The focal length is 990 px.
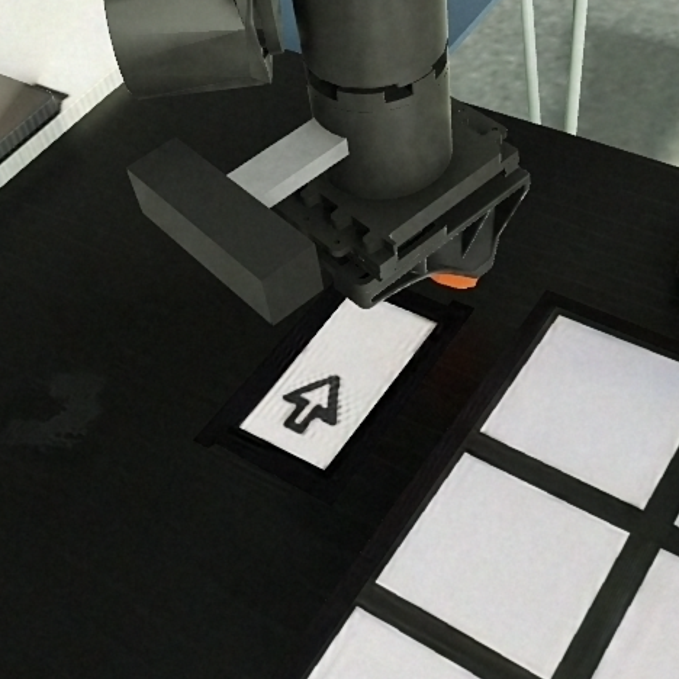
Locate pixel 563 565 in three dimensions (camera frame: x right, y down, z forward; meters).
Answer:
(0.101, 0.102, 0.449)

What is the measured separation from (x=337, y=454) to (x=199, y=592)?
9.7 centimetres

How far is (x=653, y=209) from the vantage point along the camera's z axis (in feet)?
1.939

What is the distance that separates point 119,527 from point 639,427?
0.261m

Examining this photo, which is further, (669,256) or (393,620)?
(669,256)

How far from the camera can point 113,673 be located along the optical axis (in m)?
0.432

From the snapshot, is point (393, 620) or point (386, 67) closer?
point (386, 67)

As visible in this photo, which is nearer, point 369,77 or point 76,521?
point 369,77

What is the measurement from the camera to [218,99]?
0.696 m

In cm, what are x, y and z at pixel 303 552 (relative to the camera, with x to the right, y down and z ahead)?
(-1.7, 10.1, 46.4)

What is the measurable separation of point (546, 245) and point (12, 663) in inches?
14.31

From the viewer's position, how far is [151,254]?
601 mm

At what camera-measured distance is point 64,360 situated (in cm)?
55.2

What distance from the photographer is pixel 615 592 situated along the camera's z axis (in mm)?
439

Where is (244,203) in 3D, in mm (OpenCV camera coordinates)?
(-36, -51, 374)

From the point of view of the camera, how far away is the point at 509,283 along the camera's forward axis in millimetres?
563

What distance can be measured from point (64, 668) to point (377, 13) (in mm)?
308

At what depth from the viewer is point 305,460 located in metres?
0.497

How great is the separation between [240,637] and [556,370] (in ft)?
0.699

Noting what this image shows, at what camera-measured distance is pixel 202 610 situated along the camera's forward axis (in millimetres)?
449

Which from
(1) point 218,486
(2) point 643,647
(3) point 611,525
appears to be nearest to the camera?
(2) point 643,647

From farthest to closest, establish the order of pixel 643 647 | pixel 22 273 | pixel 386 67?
pixel 22 273
pixel 643 647
pixel 386 67

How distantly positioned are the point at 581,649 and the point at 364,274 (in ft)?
0.606
